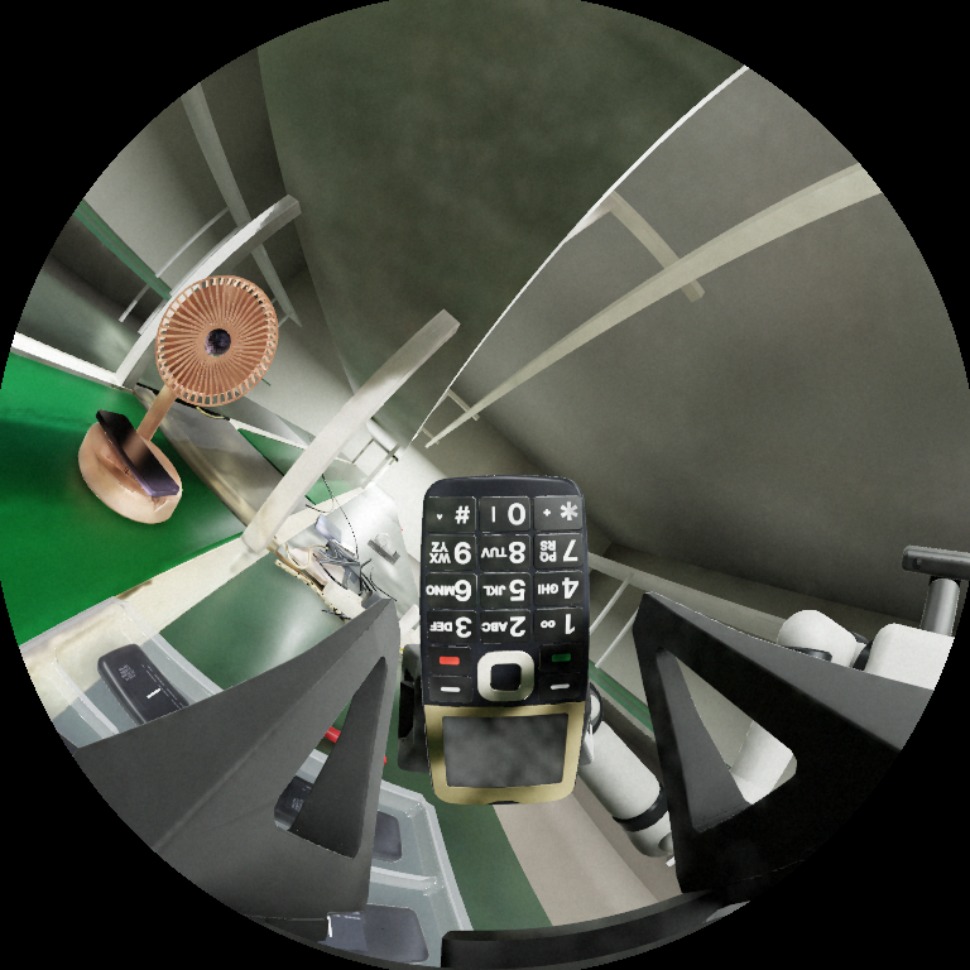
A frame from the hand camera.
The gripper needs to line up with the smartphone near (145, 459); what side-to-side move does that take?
About 405 millimetres left, I think.
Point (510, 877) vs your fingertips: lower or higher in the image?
In the image, point (510, 877) appears lower than the fingertips.
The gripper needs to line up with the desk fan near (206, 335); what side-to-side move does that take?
About 333 millimetres left, I think.
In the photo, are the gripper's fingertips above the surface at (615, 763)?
Yes.
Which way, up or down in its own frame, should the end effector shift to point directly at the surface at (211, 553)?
The gripper should go down.
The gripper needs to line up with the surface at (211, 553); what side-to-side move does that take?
About 361 millimetres left, I think.
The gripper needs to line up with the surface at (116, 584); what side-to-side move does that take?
About 328 millimetres left, I think.
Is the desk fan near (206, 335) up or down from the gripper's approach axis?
It's up in the gripper's frame.
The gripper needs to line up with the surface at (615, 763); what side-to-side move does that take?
About 112 millimetres right, I think.
